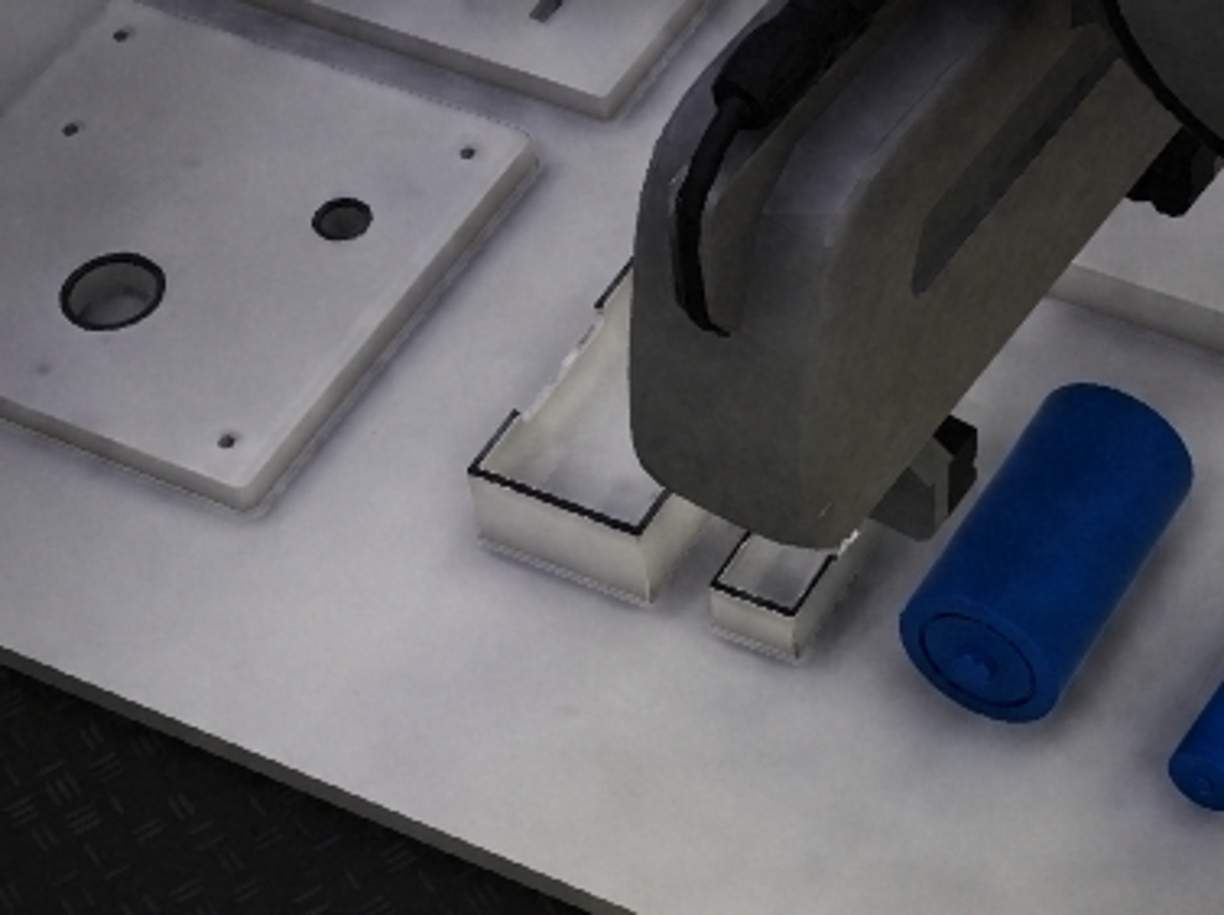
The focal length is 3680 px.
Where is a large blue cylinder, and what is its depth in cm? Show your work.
Location: (1063, 533)
Edge pixels: (951, 699), (1147, 405)
Apparent size = √((1147 − 951)² + (699 − 405)²) = 353 px
Real size ≈ 6.6 cm
Depth = focal length × real size / apparent size = 3680 × 6.6 / 353 = 68.8 cm
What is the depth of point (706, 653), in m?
0.69
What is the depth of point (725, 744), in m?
0.68
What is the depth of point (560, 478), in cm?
71.7
